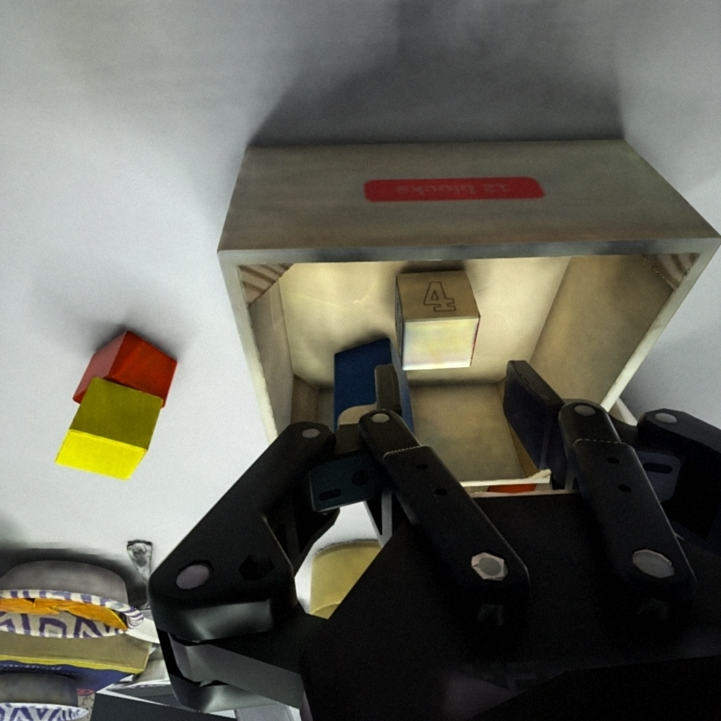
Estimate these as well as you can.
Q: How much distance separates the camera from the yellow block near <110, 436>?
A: 18.7 cm
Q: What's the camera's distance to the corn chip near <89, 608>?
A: 45.5 cm
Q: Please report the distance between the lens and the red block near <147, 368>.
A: 21.7 cm
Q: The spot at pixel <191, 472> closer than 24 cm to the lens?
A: No
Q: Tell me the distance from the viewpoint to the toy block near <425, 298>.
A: 18.3 cm
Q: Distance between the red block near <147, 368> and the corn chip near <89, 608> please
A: 37.4 cm
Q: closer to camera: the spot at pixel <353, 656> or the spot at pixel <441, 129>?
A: The spot at pixel <353, 656>
